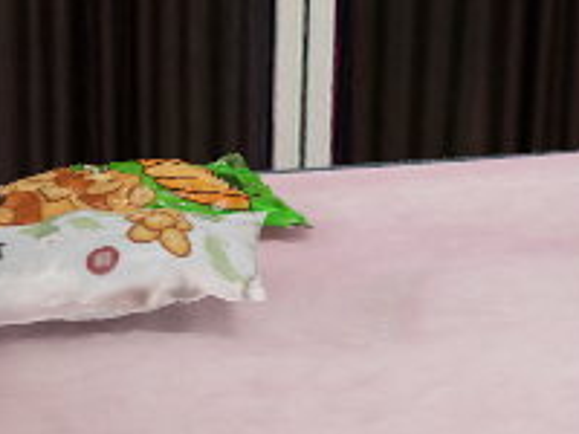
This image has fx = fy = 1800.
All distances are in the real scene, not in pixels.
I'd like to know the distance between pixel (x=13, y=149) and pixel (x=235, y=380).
approx. 0.646 meters

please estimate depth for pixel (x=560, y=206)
approx. 1.094 meters

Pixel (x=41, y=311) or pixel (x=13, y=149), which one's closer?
pixel (x=41, y=311)

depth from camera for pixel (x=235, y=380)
approx. 0.822 meters

